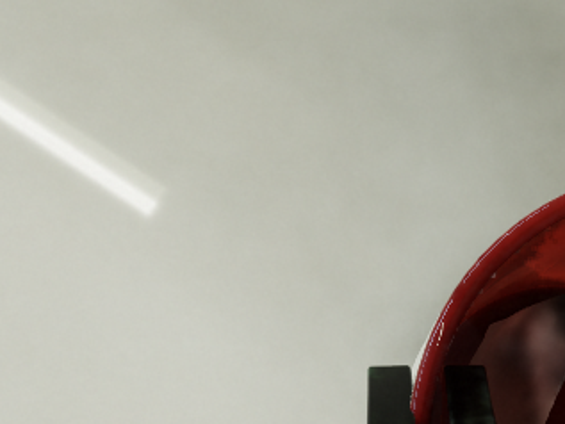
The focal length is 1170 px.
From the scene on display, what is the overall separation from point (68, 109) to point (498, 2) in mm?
116

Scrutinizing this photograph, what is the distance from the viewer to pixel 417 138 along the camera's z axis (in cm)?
30.4

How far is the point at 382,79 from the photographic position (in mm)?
307

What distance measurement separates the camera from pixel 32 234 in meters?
0.31

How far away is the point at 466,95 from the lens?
305 mm

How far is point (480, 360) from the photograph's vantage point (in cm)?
25.7

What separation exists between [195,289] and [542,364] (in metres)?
0.10

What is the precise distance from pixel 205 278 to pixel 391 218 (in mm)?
50

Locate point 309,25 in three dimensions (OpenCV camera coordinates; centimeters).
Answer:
(0.7, -4.9, 31.1)

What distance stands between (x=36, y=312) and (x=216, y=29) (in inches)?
3.44

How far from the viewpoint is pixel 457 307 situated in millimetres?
180

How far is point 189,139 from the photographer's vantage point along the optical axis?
30.9 centimetres

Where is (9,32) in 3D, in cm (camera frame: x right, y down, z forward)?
(-7.2, -4.7, 31.6)

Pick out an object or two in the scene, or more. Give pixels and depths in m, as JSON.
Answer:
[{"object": "paper scrap", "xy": [532, 387], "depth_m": 0.234}]

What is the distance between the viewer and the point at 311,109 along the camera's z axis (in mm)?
307
